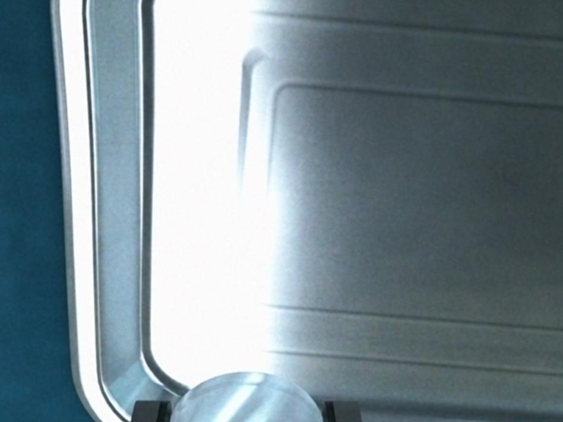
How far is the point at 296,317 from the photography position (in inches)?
9.07

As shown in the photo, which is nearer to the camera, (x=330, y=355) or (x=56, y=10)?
(x=56, y=10)

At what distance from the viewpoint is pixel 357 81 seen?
0.195 m

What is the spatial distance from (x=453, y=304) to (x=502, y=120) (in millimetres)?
63

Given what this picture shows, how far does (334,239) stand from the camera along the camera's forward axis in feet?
0.713

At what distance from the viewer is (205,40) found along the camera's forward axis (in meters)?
0.190

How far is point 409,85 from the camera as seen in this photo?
196mm

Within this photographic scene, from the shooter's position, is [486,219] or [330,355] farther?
[330,355]

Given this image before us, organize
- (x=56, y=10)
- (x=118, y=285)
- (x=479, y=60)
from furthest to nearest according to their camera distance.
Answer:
(x=118, y=285) > (x=479, y=60) > (x=56, y=10)

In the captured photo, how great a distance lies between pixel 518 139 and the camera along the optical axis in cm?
20.3

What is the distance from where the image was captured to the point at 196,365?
0.239 meters

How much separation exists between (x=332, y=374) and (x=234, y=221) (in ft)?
0.223

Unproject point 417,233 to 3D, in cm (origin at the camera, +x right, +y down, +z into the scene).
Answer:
(4.2, 0.7, 21.7)

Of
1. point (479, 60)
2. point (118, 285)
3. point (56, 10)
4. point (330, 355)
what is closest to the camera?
point (56, 10)

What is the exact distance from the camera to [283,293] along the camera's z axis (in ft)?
0.742

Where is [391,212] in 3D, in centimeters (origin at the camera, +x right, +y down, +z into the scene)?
(3.4, 0.0, 21.3)

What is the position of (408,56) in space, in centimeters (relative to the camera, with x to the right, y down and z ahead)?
(3.5, -4.3, 19.2)

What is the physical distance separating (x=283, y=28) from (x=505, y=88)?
0.211 ft

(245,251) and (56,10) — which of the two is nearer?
(56,10)

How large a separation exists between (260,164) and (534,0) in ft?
0.283

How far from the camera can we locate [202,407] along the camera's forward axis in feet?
0.428
